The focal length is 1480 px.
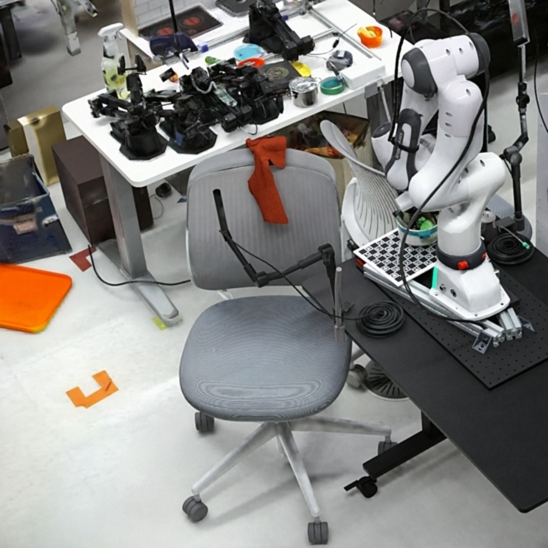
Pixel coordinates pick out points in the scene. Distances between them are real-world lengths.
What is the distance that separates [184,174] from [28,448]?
5.009ft

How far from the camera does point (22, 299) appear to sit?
17.646 feet

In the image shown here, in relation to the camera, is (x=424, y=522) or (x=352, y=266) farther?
(x=424, y=522)

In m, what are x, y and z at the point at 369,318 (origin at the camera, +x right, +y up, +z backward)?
(0.253, -0.119, -3.930)

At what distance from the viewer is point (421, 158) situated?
12.579ft

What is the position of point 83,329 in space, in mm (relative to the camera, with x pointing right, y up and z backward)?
(-677, -195, -5252)

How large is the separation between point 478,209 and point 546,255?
1.23 m

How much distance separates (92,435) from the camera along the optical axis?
190.28 inches

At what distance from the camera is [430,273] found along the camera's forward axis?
4.06m

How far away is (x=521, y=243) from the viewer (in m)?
4.10

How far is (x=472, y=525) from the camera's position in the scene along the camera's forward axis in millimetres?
4374

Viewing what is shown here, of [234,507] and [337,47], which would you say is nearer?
[234,507]

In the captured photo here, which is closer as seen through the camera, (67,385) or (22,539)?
(22,539)

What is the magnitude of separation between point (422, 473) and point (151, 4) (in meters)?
2.15

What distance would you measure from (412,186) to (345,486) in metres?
1.18

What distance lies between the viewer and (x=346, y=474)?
458.2 centimetres

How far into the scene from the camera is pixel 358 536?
14.389 feet

